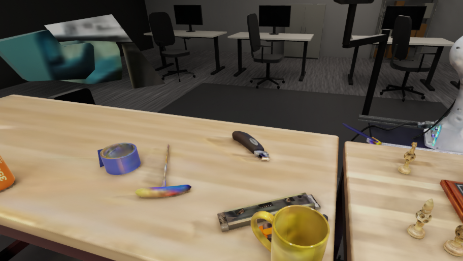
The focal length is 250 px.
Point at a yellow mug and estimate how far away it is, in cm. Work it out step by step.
Location: (289, 224)
Opposite edges: (271, 253), (328, 224)
Span in pixels = √((328 - 271)² + (253 - 224)²) = 64 px
Physical span ≈ 10.2 cm
Depth = focal length · physical span / span in pixels = 250 · 10.2 / 64 = 39.8 cm
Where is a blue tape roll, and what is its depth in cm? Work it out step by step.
Location: (123, 163)
Opposite edges: (99, 163), (138, 154)
Span in pixels = √((138 - 99)² + (163 - 154)²) = 40 px
Physical span ≈ 11.1 cm
Depth = focal length · physical span / span in pixels = 250 · 11.1 / 40 = 69.4 cm
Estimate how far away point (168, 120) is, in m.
0.955
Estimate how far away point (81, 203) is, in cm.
57.1
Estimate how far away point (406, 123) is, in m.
1.023
